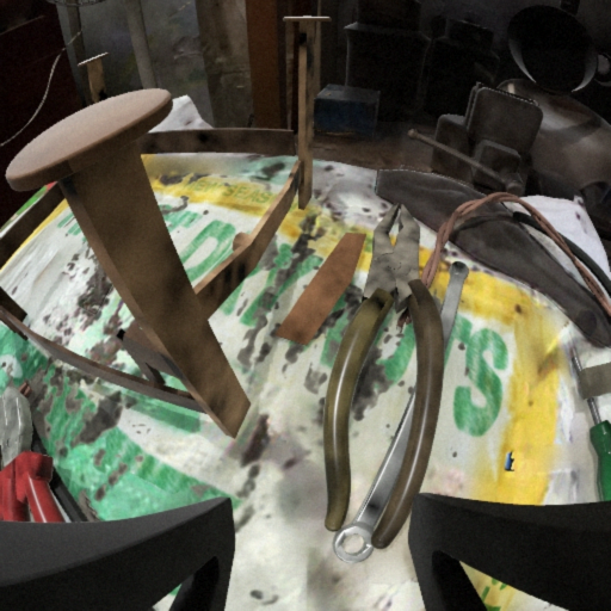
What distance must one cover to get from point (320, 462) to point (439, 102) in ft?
2.62

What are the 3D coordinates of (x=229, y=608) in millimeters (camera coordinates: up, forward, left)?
(-136, 91, 34)

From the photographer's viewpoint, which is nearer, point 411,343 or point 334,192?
point 411,343

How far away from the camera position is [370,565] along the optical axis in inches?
4.09

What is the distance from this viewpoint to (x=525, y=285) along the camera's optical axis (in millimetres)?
198

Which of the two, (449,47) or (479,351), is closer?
(479,351)

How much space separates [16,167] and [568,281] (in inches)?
11.88

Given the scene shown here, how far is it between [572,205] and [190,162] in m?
0.41

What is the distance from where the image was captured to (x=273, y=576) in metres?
0.10

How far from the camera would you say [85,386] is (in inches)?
6.01

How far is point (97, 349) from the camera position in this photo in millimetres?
168

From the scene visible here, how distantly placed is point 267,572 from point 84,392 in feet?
0.47

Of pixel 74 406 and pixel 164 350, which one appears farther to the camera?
pixel 74 406

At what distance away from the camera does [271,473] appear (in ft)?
0.43

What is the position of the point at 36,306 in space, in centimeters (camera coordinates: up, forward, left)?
(0.0, 18.7, 21.7)

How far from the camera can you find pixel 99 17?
688 mm

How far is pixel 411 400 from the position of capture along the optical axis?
146mm

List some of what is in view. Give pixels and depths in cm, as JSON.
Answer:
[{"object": "black pan", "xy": [549, 62], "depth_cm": 29.7}, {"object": "olive handled pliers", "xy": [390, 276], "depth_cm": 18.2}]
